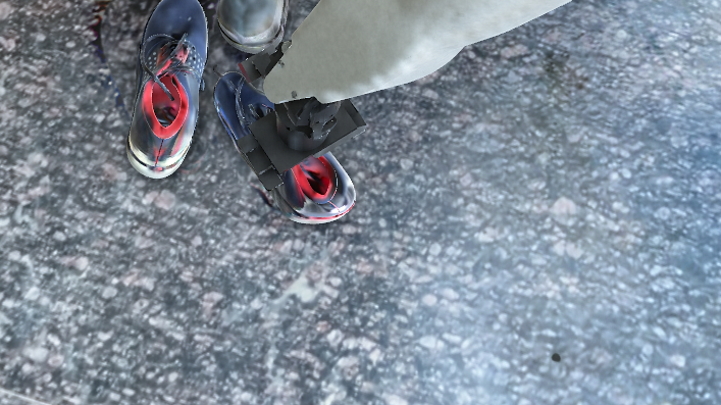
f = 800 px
**How far does the camera sit from the blue sneaker seen at (163, 150)?**
98.2 centimeters

**Calculate the distance from point (43, 322) to the blue sneaker seen at (163, 150).**
25.3 centimeters

**I need to know: is point (681, 371) over 200 centimeters from the camera? Yes or no?**
no

